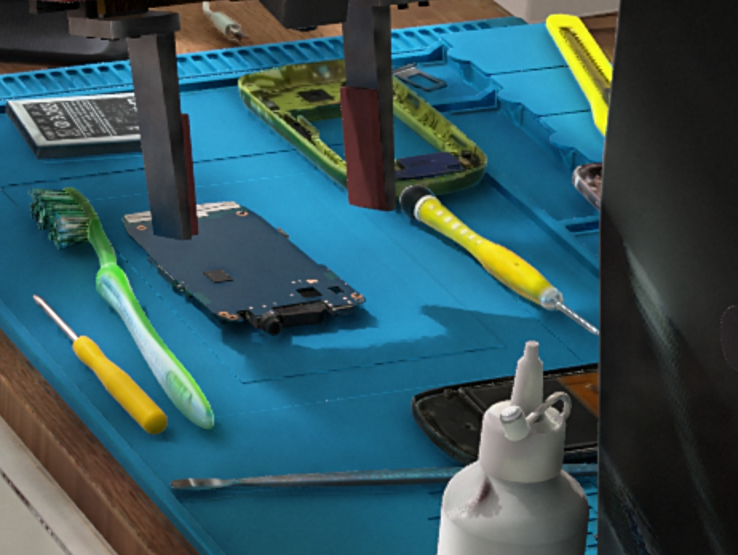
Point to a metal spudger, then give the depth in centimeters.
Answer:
[448,472], 165.8 centimeters

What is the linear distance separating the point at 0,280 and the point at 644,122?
1.345 feet

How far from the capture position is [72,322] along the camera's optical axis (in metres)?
1.749

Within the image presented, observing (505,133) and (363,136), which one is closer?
(363,136)

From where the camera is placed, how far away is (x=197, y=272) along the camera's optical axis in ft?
5.841

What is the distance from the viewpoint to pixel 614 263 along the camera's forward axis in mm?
1453

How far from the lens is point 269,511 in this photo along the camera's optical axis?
5.364ft

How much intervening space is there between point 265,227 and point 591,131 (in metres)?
0.152

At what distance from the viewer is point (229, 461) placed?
5.460ft

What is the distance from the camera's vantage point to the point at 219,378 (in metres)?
1.720

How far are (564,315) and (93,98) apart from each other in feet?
0.752

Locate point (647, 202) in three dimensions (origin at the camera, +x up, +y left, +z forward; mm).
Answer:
(21, -78, 1427)

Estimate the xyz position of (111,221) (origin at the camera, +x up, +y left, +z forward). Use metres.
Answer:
(0.020, 0.092, 1.827)

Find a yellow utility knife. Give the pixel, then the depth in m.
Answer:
(599,69), 1.948 m

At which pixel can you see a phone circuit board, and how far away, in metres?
(224,275), 1.778 metres

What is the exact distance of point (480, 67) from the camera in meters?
1.956

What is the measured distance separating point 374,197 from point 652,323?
1.094 feet

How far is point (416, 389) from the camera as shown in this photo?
1.723 metres
